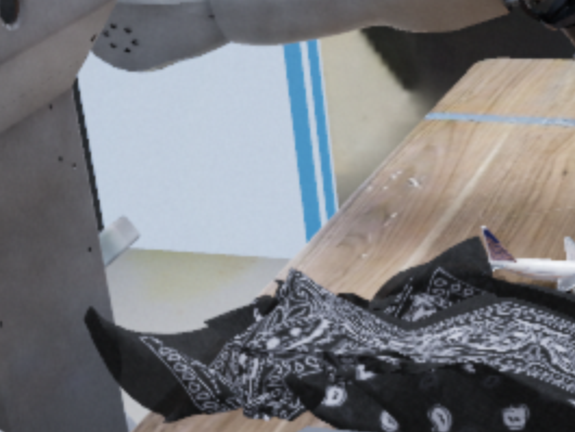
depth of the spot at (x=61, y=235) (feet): 4.0
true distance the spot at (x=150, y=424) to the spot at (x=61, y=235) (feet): 0.6
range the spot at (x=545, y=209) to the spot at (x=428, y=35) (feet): 5.7
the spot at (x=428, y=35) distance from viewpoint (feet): 10.1
